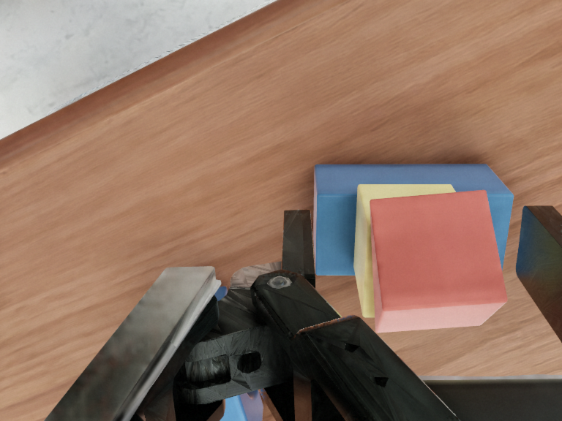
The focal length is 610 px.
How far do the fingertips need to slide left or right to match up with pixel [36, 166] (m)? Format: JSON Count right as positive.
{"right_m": -0.124}
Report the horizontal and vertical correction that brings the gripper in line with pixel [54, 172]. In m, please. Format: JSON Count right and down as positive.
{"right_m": -0.118, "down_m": -0.001}
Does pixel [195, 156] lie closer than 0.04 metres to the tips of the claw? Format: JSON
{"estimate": false}
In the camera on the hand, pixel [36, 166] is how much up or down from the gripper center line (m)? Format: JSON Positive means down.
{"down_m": -0.003}
